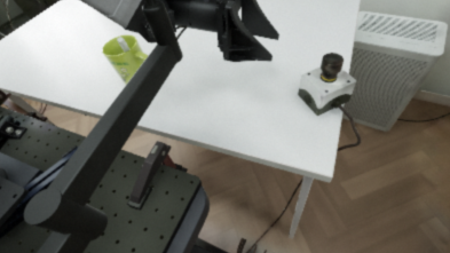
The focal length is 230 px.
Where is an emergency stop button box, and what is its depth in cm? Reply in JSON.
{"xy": [322, 81], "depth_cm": 45.4}
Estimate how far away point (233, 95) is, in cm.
54.2
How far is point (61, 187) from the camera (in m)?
0.17
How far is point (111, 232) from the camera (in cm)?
35.1
